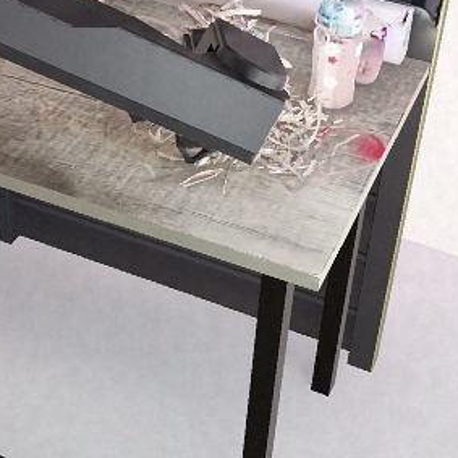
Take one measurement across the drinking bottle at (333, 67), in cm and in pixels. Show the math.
Real span ~ 6.8 cm
Edge pixels: (312, 65), (355, 70)
Span in the image = sqrt((355 - 312)**2 + (70 - 65)**2) = 43 px
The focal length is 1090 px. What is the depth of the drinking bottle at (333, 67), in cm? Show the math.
Distance from the camera = focal length * real span / span in the image = 1090 * 6.8 / 43 = 172.4 cm
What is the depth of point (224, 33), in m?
1.202
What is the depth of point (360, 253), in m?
2.212
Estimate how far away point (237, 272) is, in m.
2.388
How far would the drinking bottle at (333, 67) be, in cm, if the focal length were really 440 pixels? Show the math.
Distance from the camera = focal length * real span / span in the image = 440 * 6.8 / 43 = 69.6 cm
